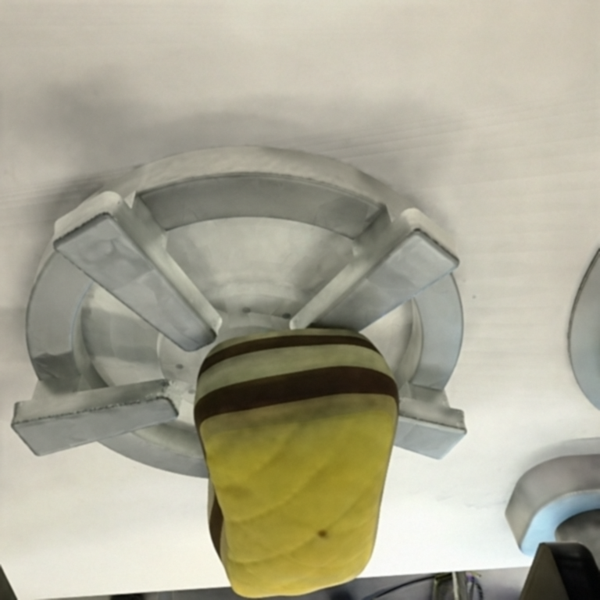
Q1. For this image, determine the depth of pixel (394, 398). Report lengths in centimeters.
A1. 14.8 centimeters

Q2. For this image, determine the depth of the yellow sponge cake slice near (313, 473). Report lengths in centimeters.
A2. 14.3 centimeters

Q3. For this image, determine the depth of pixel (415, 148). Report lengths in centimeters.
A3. 15.9 centimeters

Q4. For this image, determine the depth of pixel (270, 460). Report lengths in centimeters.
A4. 14.0 centimeters

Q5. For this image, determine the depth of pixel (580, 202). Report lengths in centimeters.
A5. 17.4 centimeters

